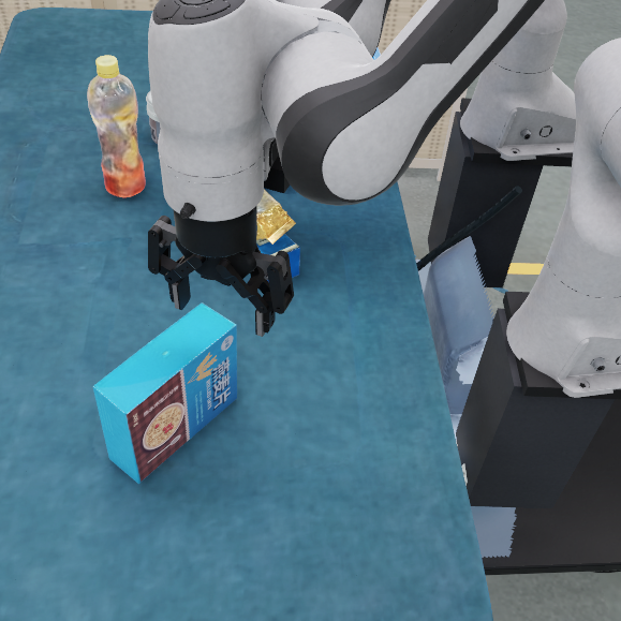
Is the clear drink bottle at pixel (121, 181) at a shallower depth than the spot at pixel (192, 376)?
no
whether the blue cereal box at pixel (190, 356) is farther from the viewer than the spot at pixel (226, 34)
yes
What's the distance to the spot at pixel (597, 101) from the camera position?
819 mm
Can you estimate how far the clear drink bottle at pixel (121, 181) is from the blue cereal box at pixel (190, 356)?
466 mm
